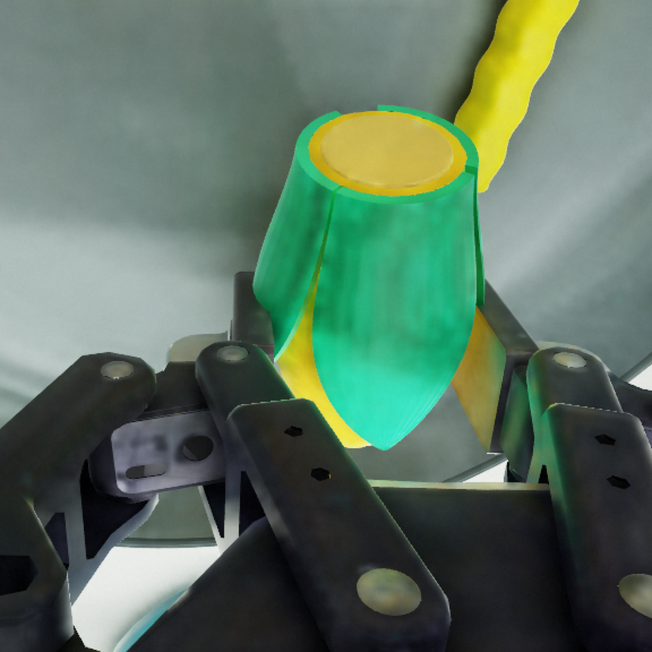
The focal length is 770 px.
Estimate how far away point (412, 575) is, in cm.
7.5
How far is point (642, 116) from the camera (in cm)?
18.6
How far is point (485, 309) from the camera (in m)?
0.15
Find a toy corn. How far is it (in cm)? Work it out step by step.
Pixel: (376, 360)
Edges: (265, 239), (475, 309)
Size in the image = sqrt((475 - 265)^2 + (309 - 239)^2) = 221 px
Actual size: about 4.0 cm
Depth = focal length * actual size / size in the image = 770 * 4.0 / 221 = 13.9 cm
